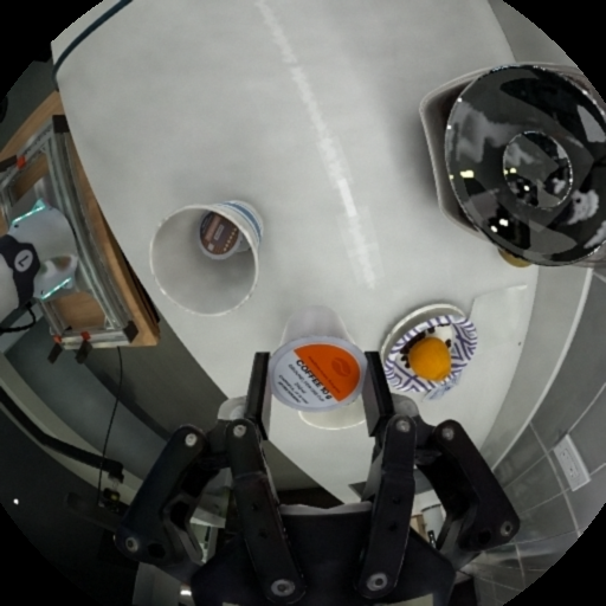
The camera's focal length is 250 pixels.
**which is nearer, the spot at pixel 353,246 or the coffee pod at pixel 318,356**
the coffee pod at pixel 318,356

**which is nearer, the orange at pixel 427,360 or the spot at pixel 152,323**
the orange at pixel 427,360

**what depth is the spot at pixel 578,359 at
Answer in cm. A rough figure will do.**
22 cm

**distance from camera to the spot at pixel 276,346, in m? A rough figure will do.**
0.35 m

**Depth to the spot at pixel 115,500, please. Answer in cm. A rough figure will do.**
25 cm

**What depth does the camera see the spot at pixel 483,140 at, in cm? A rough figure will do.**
10 cm

